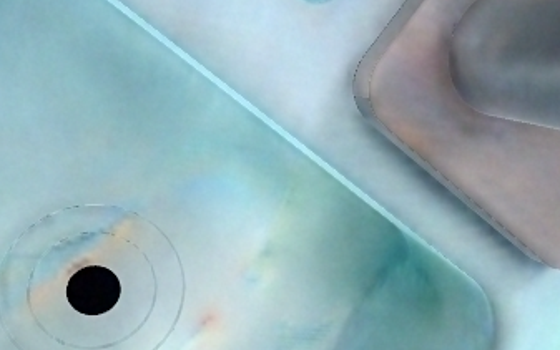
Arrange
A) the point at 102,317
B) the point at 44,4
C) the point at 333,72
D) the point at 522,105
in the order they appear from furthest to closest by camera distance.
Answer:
the point at 102,317 → the point at 44,4 → the point at 333,72 → the point at 522,105

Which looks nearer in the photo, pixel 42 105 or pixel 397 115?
pixel 397 115

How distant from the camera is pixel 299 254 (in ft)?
0.664

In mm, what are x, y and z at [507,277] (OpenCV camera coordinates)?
(64, 29, 156)

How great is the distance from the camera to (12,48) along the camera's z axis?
6.41 inches

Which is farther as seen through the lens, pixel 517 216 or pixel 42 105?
pixel 42 105

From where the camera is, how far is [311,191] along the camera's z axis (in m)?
0.197

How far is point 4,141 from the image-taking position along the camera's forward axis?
16.9 centimetres

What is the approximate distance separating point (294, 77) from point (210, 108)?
0.060 meters

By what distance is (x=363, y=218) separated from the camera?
8.06 inches

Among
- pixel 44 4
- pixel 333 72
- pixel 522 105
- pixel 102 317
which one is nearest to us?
pixel 522 105

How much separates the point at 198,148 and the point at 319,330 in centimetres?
8.6

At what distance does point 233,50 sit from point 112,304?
0.131 metres

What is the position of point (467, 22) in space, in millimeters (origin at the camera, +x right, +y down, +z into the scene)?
(41, -33, 121)

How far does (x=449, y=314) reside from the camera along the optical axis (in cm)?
18.3

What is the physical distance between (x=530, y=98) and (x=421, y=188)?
4.4cm

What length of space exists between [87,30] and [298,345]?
0.444 feet

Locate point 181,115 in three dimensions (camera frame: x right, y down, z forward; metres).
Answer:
(-0.032, -0.019, 0.180)

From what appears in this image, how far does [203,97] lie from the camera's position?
0.180 metres

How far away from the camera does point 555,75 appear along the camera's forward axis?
0.095 metres

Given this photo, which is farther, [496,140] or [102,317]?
[102,317]

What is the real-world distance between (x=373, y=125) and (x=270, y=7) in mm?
37

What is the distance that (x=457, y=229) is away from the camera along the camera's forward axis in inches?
5.83
